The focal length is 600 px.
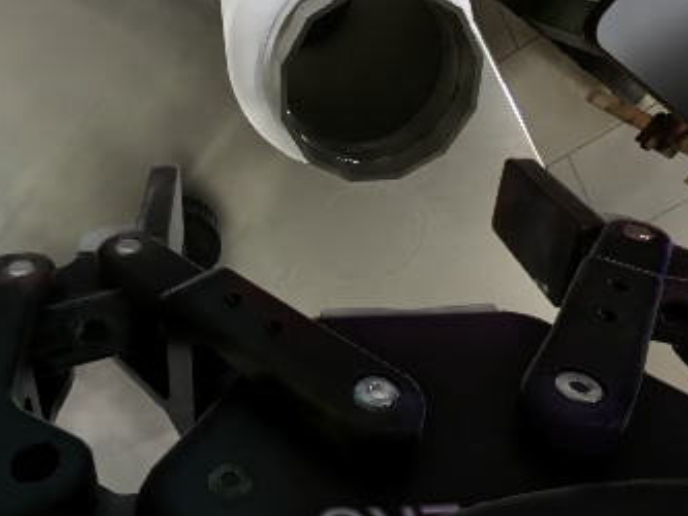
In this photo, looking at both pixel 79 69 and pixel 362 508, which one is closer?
pixel 362 508

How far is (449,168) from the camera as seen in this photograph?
476mm

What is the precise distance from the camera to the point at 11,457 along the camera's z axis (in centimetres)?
6.8

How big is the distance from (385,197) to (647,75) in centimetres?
30.2

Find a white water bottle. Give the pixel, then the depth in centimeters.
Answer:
(348, 7), 38.1 centimeters

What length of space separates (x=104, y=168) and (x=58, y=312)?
349 mm

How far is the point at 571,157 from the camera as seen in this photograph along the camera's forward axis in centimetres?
151.7

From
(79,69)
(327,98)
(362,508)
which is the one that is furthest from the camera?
(79,69)

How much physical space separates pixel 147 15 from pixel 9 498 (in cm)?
36.8

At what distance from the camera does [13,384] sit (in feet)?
0.259

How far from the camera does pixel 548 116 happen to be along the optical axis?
1444mm

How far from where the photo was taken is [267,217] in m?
0.468

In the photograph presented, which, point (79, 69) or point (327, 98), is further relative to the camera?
point (79, 69)

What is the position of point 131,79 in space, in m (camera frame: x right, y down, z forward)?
(-0.147, -0.123, 0.388)

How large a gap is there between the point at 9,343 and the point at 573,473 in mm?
77

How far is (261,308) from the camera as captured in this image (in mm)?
89

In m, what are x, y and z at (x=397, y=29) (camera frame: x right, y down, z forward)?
(0.024, -0.112, 0.292)

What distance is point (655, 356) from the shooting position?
59.02 inches
